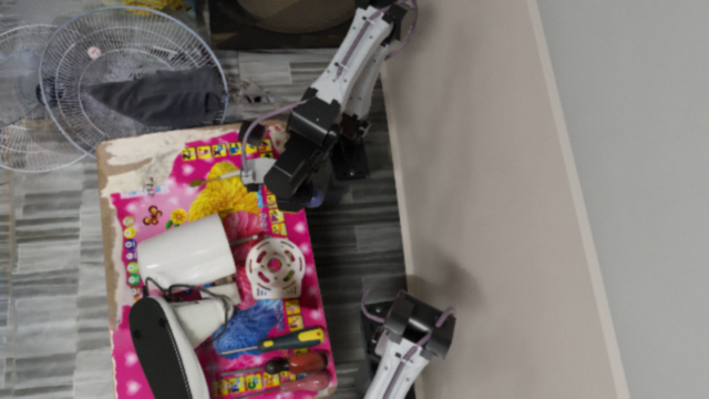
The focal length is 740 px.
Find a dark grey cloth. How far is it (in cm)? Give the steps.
Position in the image: (136, 99)
Opposite edges: (104, 105), (221, 94)
Apparent size = sqrt((221 - 104)**2 + (105 - 94)**2) = 118 px
Physical size ~ 28.4 cm
Depth = focal length * physical size / apparent size = 740 * 28.4 / 118 = 178.1 cm
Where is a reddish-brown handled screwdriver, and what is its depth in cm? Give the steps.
Position in the image: (275, 367)
Opposite edges: (264, 367), (327, 359)
Apparent size = sqrt((327 - 264)**2 + (367 - 359)**2) = 64 px
Physical size ~ 11.8 cm
Depth = focal length * physical size / apparent size = 740 * 11.8 / 64 = 136.4 cm
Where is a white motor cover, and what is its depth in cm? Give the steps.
Position in the image: (280, 253)
Opposite edges: (275, 237), (275, 298)
Apparent size = 298 - 237 = 61 px
Physical size ~ 12.7 cm
Depth = focal length * physical size / apparent size = 740 * 12.7 / 61 = 154.1 cm
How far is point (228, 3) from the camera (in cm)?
186.0
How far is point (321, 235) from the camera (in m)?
1.853
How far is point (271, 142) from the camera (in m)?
1.601
